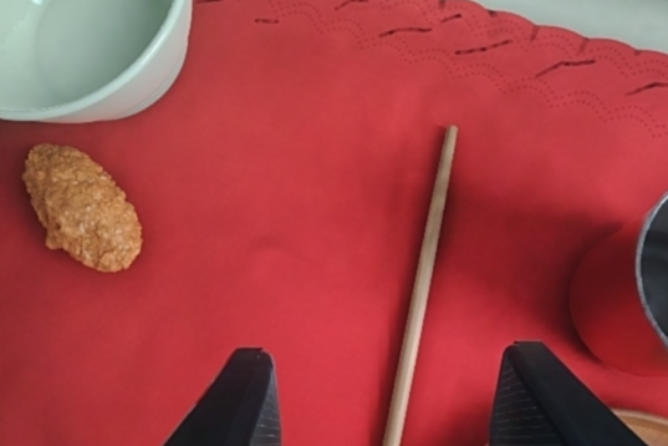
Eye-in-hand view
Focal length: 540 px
For alignment with the brown chopstick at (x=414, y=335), the direction of travel is right.
For alignment with the spot at (x=597, y=89), the direction of travel is right.
For alignment with the spot at (x=467, y=212), the direction of travel is right.
